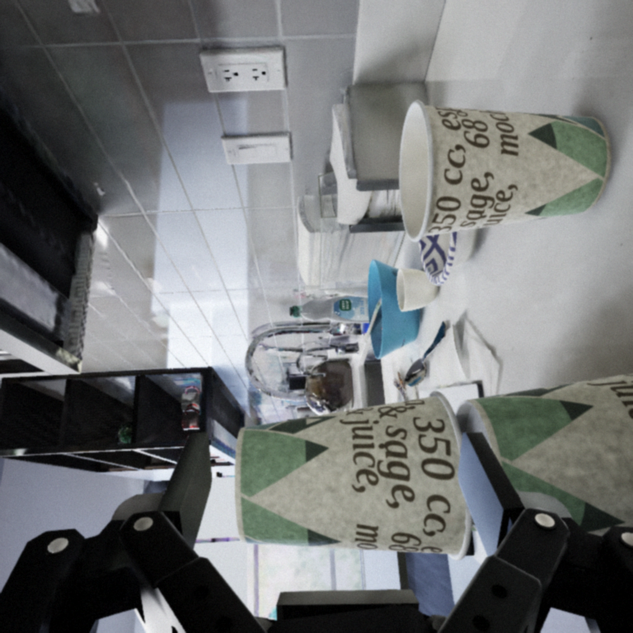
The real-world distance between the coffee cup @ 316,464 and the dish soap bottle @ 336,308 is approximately 102 cm.
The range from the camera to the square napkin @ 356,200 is 72 cm.
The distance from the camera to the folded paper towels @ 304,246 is 97 cm.
